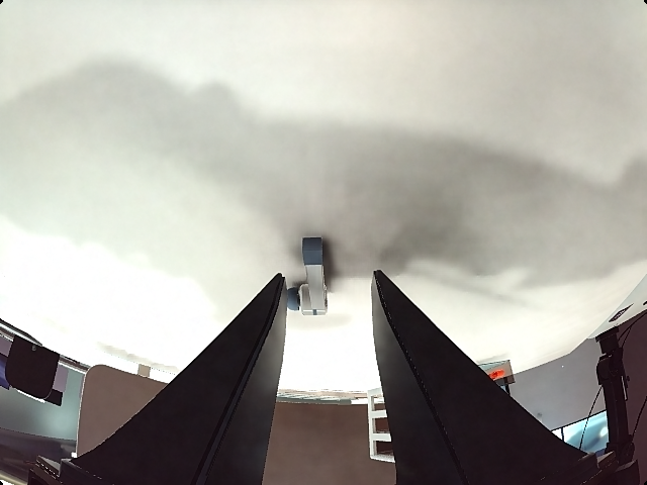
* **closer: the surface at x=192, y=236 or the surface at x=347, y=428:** surface at x=192, y=236
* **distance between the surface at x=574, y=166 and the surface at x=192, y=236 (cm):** 13.0
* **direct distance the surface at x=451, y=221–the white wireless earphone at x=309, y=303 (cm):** 6.0
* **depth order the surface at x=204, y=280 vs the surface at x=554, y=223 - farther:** surface at x=204, y=280
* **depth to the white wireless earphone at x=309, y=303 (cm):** 10.6
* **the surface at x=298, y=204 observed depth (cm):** 7.7
